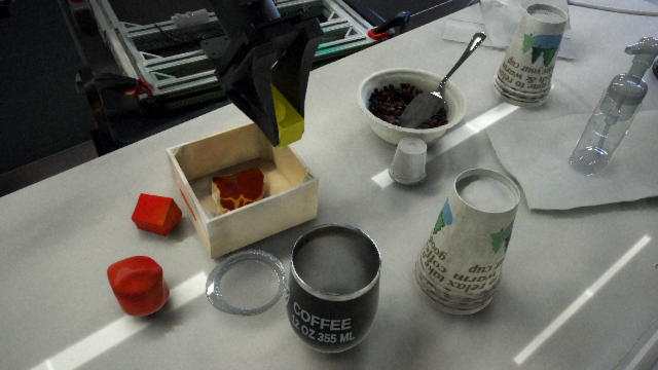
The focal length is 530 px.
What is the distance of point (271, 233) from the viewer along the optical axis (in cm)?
61.7

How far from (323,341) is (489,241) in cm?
17.8

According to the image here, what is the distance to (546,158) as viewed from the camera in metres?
0.726

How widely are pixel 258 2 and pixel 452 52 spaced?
526 millimetres

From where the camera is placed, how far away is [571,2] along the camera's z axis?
936mm

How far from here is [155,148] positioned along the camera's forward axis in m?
0.718

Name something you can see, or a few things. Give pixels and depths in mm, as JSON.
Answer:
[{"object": "white bowl", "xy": [366, 89], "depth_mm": 757}, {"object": "clear tumbler lid", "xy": [248, 276], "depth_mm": 567}, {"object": "light wooden box", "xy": [292, 177], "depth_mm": 658}, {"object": "black tumbler", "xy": [345, 300], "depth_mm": 435}]

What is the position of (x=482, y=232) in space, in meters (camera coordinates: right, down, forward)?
(0.140, 0.044, 0.478)

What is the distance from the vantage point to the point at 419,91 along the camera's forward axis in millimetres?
788

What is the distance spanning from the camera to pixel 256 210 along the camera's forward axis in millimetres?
574

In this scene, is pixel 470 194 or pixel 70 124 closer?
pixel 470 194

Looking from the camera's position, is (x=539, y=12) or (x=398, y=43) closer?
(x=539, y=12)

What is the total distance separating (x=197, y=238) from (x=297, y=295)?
20.3 centimetres

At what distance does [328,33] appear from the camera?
1.085m

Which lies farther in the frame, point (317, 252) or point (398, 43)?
point (398, 43)

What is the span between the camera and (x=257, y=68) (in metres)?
0.481

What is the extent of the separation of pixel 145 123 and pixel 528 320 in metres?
0.678

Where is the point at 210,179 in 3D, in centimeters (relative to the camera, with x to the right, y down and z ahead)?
(-15.2, -0.7, 67.4)
